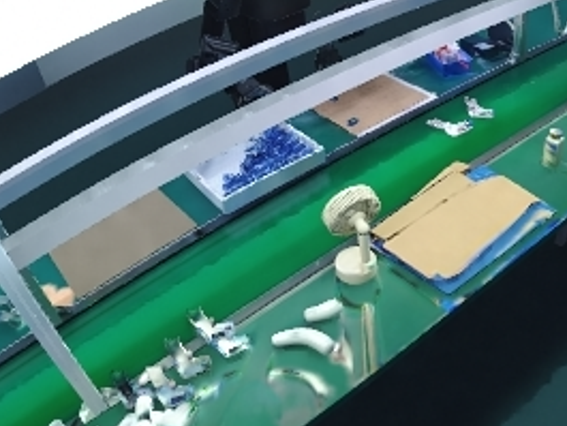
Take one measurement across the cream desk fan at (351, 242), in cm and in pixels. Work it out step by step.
True span ~ 25.8 cm
Edge pixels: (351, 186), (351, 284)
Apparent span = 284 - 186 = 98 px
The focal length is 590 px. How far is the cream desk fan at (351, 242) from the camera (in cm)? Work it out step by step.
Distance from the camera = focal length * true span / apparent span = 590 * 25.8 / 98 = 155.3 cm
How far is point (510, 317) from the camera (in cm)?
238.2
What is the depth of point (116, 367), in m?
1.462
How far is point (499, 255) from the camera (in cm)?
151.5
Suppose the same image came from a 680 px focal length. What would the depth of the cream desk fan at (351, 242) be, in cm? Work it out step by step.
Distance from the camera = focal length * true span / apparent span = 680 * 25.8 / 98 = 179.0 cm
